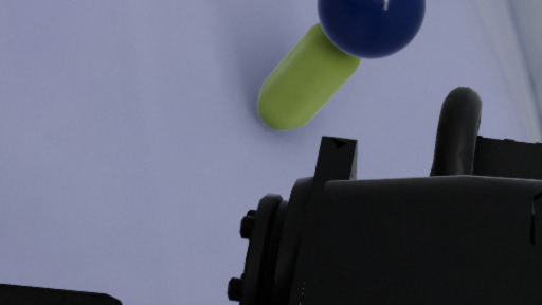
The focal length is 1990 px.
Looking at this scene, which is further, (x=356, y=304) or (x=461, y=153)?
(x=461, y=153)

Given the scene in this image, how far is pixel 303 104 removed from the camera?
665mm

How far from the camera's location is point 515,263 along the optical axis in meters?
0.252

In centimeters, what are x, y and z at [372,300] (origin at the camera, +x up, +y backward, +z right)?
(-1.9, -25.2, 1.3)

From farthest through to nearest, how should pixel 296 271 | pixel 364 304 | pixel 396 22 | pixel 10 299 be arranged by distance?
pixel 396 22 → pixel 10 299 → pixel 296 271 → pixel 364 304

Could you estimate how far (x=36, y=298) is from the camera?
398 millimetres

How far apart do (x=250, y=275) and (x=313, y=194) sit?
0.057 ft

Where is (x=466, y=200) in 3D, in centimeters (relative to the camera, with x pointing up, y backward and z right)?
(-0.6, -26.1, 2.6)

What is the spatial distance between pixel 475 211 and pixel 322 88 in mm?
399

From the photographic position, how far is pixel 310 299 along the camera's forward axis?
0.255m

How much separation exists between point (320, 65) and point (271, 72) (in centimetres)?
3.2

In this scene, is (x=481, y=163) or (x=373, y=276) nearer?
(x=373, y=276)

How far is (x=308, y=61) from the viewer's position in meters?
0.652

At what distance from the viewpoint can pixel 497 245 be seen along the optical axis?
25.5cm

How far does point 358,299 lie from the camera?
0.253 metres

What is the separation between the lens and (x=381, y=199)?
26.4 cm

